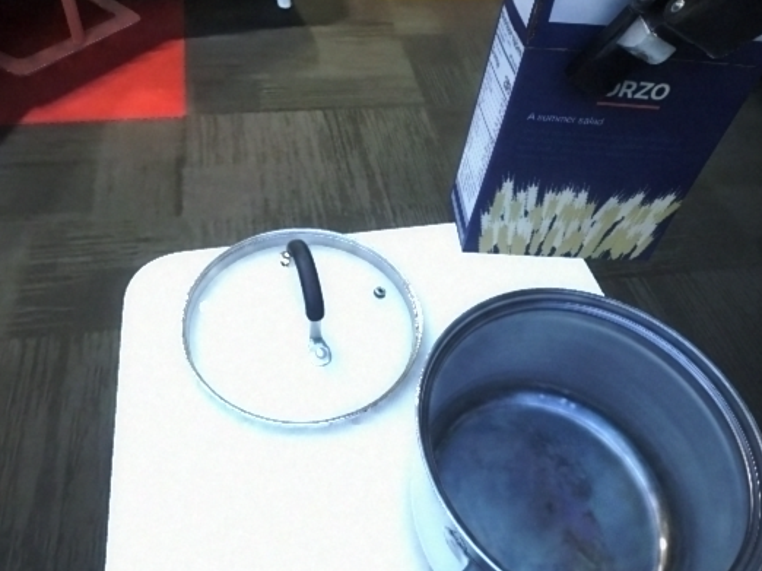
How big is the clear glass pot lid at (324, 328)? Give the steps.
Real size: about 16.5 cm
Endpoints: (179, 328), (421, 328)
Apparent size = 421 - 179 = 242 px
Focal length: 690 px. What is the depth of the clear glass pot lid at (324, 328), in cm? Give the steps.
Distance from the camera = focal length * real size / apparent size = 690 * 16.5 / 242 = 47.0 cm
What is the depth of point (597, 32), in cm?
28.2
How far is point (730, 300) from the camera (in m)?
1.391
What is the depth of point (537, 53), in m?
0.287
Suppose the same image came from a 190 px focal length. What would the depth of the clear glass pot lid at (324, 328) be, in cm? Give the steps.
Distance from the camera = focal length * real size / apparent size = 190 * 16.5 / 242 = 13.0 cm
